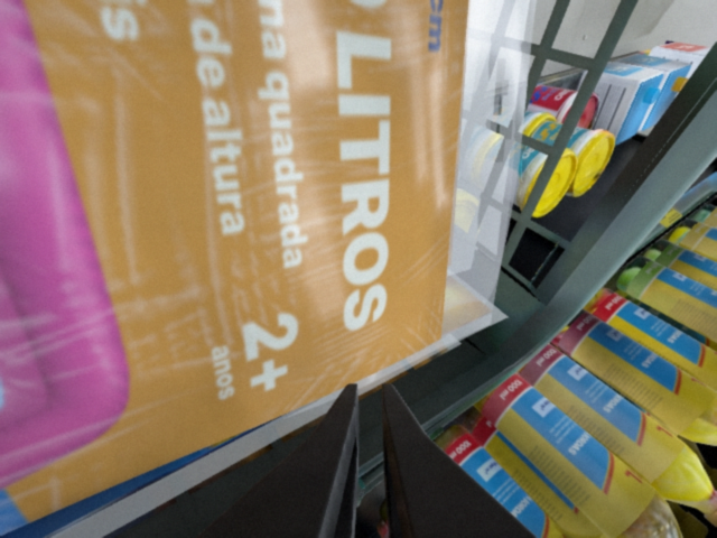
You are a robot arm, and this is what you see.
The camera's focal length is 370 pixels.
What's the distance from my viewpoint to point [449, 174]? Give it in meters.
0.191

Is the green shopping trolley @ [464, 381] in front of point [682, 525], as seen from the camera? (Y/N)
Y

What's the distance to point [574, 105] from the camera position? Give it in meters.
0.202

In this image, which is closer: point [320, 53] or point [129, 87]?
point [129, 87]

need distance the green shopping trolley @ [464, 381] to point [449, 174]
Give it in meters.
0.129

